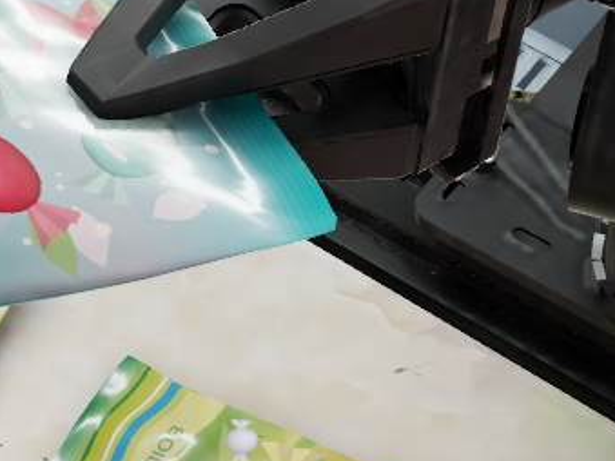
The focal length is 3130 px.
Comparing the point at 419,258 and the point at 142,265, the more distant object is the point at 419,258.
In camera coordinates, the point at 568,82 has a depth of 119 centimeters.
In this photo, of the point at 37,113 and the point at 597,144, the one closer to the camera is the point at 37,113.
